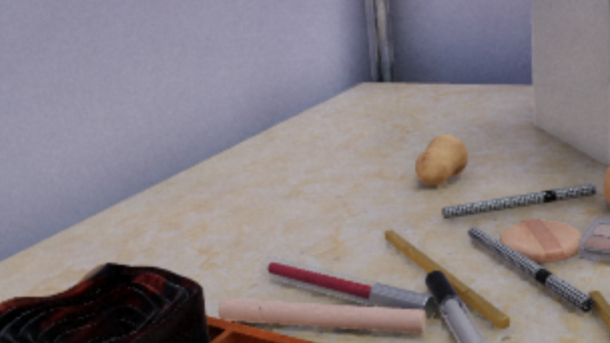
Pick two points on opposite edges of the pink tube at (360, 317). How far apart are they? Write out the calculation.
Physical span ≈ 10.4 cm
Opposite edges: (259, 311), (424, 321)
Span in pixels = sqrt((424 - 259)^2 + (321 - 311)^2) = 165 px
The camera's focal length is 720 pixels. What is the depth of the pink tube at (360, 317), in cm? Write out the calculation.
Distance = focal length * physical span / span in pixels = 720 * 10.4 / 165 = 45.4 cm
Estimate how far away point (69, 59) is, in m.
0.63
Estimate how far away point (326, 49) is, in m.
1.04
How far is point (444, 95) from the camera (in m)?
0.99
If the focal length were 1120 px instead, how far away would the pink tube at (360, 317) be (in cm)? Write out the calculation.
Distance = focal length * physical span / span in pixels = 1120 * 10.4 / 165 = 70.6 cm
